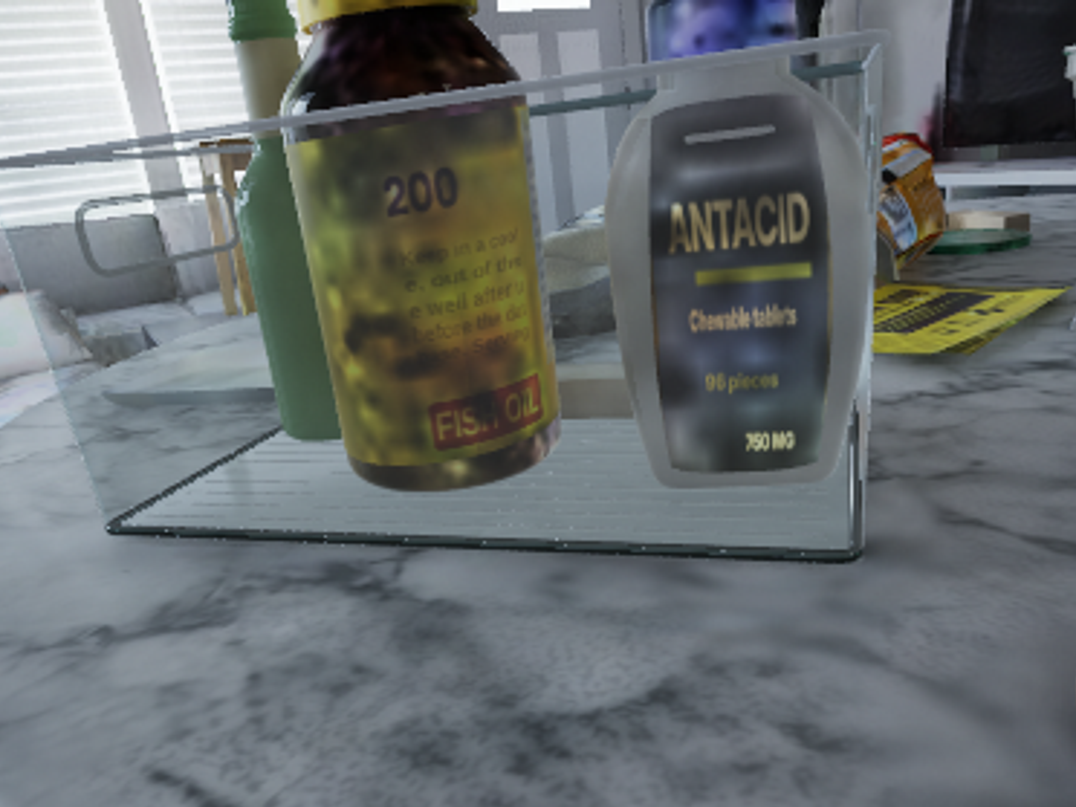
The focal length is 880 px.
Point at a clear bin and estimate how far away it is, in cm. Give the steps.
Location: (658, 328)
Edges: (433, 95), (500, 552)
Size in the image = √((500 - 433)² + (552 - 95)²) = 462 px
Physical size ≈ 12.2 cm
Distance from the camera = focal length · physical size / size in the image = 880 · 12.2 / 462 = 23.2 cm
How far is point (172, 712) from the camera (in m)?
0.197
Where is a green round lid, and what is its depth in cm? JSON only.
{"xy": [976, 244], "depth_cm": 63.0}
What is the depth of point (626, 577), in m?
0.233
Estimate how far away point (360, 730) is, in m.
0.183
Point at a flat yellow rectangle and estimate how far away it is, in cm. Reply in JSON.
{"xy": [950, 319], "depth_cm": 44.8}
